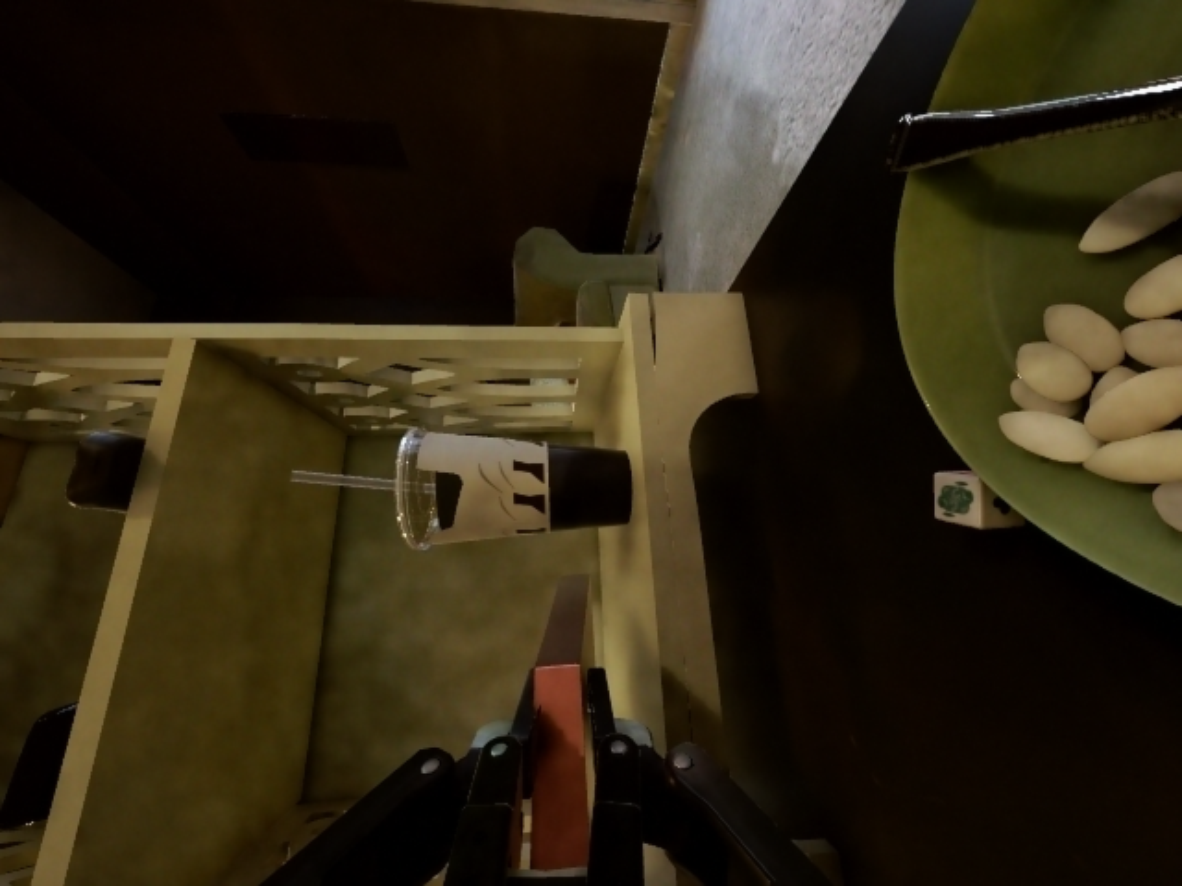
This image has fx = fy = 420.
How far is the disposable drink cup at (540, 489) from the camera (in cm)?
28.0
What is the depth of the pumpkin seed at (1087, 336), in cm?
10.2
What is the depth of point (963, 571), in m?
0.149
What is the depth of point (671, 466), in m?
0.269
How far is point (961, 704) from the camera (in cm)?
15.1
